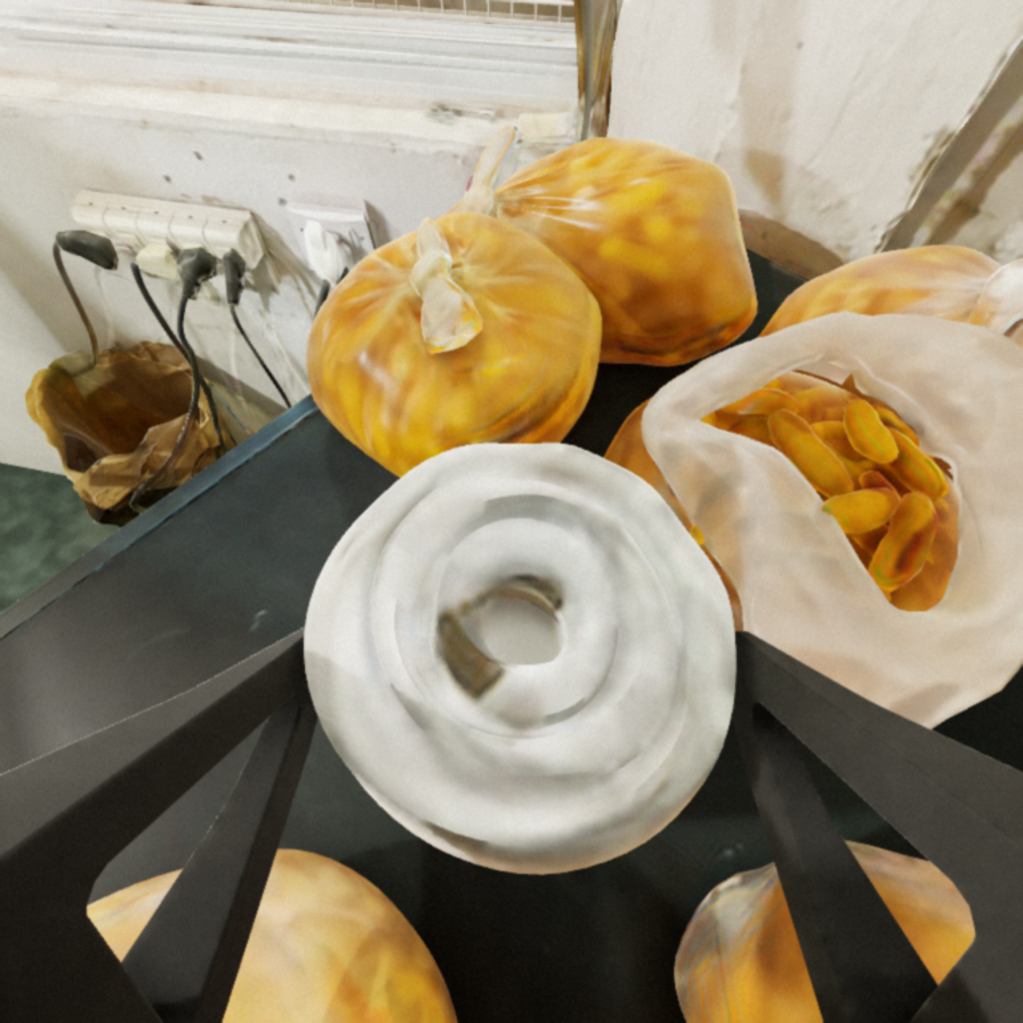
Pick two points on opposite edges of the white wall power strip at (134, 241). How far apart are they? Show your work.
Real size ≈ 22.1 cm
Endpoints: (65, 230), (258, 263)
Apparent size = √((258 − 65)² + (263 − 230)²) = 196 px
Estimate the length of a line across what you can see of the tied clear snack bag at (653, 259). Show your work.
Real size ≈ 17.1 cm
Endpoints: (501, 129), (741, 334)
Apparent size = √((741 − 501)² + (334 − 129)²) = 316 px
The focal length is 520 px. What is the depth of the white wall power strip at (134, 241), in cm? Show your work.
Distance from the camera = focal length × real size ÷ apparent size = 520 × 22.1 ÷ 196 = 58.6 cm
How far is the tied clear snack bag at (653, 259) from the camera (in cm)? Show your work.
Distance from the camera = focal length × real size ÷ apparent size = 520 × 17.1 ÷ 316 = 28.1 cm
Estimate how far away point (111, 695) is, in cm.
26.0
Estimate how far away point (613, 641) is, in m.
0.10
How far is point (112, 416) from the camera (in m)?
1.01
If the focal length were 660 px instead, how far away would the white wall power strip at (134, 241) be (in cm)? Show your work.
Distance from the camera = focal length × real size ÷ apparent size = 660 × 22.1 ÷ 196 = 74.4 cm
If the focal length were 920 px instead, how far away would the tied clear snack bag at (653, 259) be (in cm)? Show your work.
Distance from the camera = focal length × real size ÷ apparent size = 920 × 17.1 ÷ 316 = 49.8 cm
